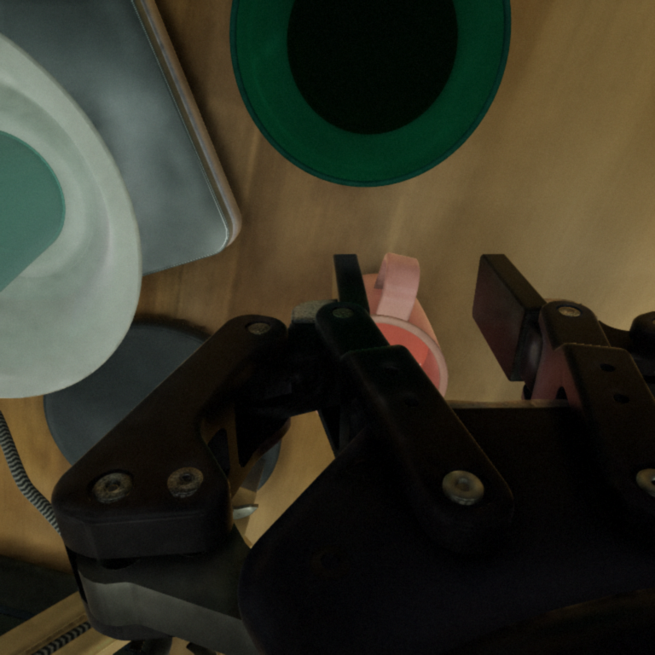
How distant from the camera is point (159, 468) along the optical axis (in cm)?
7.6

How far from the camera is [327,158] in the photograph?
0.177 m

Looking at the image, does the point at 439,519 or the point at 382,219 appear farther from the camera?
the point at 382,219

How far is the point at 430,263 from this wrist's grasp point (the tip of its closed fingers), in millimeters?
114

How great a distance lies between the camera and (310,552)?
0.068 metres

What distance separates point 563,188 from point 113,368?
0.258 metres

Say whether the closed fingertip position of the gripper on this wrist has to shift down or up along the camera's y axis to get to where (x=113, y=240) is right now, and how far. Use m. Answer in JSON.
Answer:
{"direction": "up", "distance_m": 0.020}

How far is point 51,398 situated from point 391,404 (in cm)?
30.4

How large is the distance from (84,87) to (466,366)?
23.1 cm

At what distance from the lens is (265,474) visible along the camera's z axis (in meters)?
0.342

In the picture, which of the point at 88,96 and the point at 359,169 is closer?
the point at 359,169

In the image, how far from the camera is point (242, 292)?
11.55 inches

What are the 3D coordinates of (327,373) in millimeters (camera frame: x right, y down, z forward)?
(0, 10, 120)

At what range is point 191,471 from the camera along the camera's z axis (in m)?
0.075

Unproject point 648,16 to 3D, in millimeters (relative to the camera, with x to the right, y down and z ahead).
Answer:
(130, -126, 219)

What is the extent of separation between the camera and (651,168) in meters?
0.246

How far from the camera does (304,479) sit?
354 millimetres

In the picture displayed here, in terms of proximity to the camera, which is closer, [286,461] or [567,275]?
[567,275]

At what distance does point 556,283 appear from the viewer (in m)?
0.275

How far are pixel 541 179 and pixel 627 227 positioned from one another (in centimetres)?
4.9

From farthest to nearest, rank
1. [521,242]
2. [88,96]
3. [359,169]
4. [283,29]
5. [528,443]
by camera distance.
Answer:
[521,242], [88,96], [283,29], [359,169], [528,443]

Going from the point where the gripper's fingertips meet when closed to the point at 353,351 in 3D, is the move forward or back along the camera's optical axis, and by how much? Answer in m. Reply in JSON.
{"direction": "back", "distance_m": 0.070}

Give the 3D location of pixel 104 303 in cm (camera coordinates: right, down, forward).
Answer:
(-9.4, -1.0, 22.7)

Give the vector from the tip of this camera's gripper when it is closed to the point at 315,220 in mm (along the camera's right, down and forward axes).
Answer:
(-33, -40, 105)

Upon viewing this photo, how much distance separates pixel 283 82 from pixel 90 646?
9.58 inches

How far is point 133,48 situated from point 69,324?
0.121 m

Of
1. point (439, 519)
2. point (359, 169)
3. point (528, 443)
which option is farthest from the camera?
point (359, 169)
